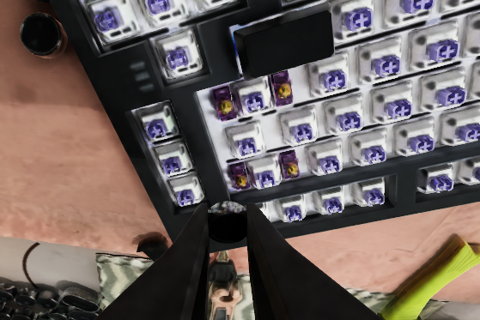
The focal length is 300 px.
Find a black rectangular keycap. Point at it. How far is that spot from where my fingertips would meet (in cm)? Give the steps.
Where the fingertips would meet: at (227, 215), depth ≈ 11.6 cm
Black rectangular keycap: at (265, 43), depth ≈ 9.8 cm
Ahead = object depth - fingertip depth = 9.8 - 11.6 = -1.8 cm
Right of the fingertips ≈ 1.1 cm
Down from the fingertips ≈ -5.8 cm
Distance = √(ahead² + right² + down²) = √((-1.8)² + 1.1² + (-5.8)²) = 6.2 cm
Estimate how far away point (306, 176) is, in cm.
14.8
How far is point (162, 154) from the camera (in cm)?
13.7
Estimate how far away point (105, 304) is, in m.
0.256
